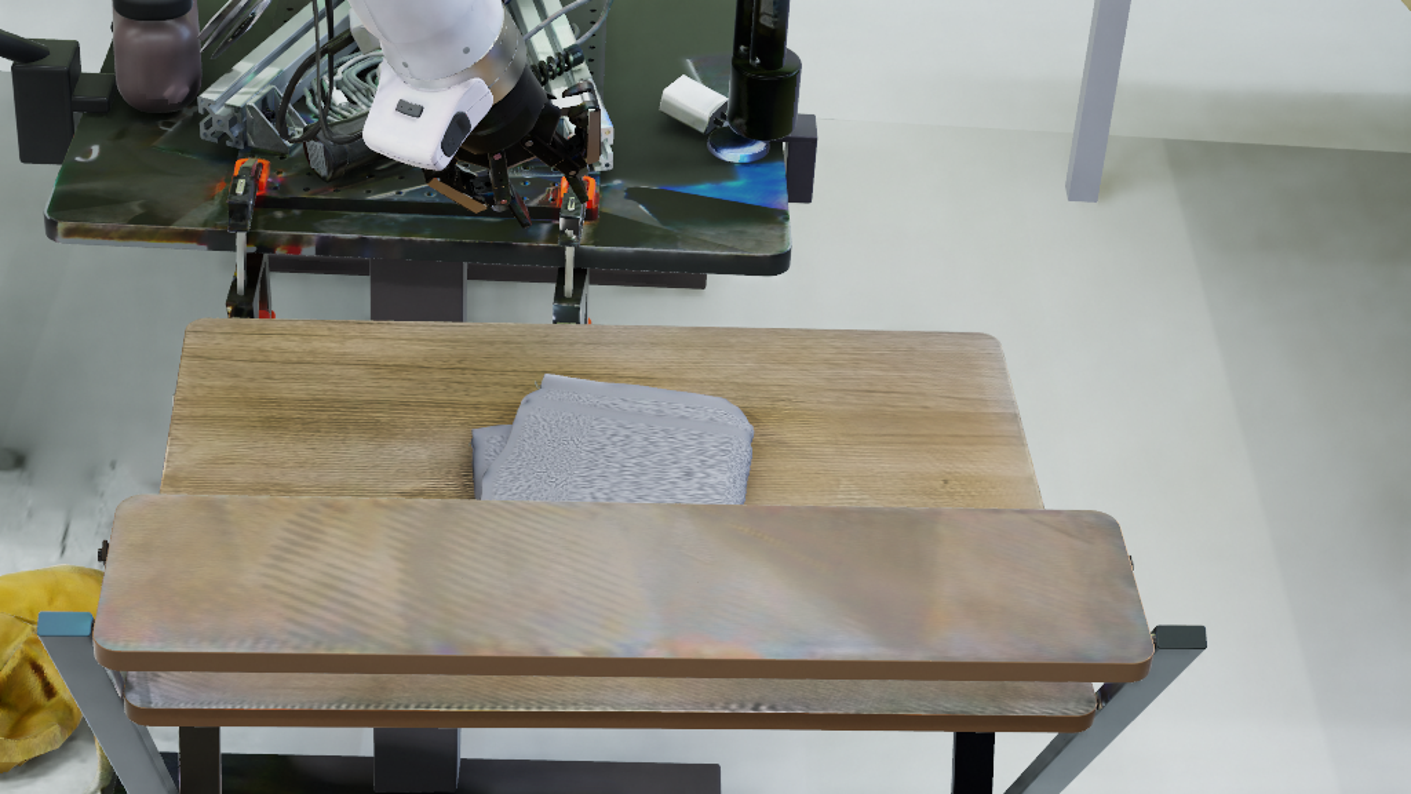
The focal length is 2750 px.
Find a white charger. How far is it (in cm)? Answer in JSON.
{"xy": [689, 105], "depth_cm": 235.4}
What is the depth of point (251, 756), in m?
2.678
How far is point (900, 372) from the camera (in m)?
2.094
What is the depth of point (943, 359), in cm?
211.3
